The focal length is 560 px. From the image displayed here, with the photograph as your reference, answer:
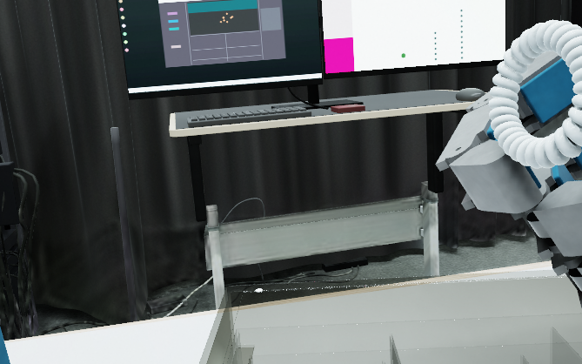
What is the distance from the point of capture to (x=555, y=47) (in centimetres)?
19.5

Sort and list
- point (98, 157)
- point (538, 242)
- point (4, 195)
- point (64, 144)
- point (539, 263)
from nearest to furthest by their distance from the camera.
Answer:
point (538, 242), point (539, 263), point (4, 195), point (98, 157), point (64, 144)

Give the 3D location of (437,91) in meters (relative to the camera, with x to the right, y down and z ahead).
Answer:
(0.487, -0.301, 1.881)

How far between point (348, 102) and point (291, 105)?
0.557 ft

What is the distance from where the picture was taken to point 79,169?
1834mm

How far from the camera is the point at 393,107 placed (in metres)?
1.435

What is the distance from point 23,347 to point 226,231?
54.40 inches

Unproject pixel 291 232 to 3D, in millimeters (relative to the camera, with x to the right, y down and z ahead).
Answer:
(-1, 172, 1906)

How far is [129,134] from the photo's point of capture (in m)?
1.955

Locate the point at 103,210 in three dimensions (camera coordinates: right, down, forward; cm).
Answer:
(-60.9, 9.1, 179.9)

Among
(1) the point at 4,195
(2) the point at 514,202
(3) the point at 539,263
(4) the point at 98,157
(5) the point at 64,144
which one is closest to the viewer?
(2) the point at 514,202

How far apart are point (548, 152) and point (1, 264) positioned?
4.731 feet

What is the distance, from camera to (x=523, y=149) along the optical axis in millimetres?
200

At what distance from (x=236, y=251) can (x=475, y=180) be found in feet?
5.508

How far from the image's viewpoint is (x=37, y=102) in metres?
1.883

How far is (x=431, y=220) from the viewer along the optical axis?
75.40 inches

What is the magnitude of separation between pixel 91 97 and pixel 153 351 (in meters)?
1.446

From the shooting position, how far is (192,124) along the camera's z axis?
4.309 feet

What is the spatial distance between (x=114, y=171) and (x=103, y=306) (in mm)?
483

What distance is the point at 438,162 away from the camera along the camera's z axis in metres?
0.254

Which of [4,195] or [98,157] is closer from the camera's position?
[4,195]

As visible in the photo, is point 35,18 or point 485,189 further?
point 35,18

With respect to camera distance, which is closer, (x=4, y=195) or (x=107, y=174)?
(x=4, y=195)
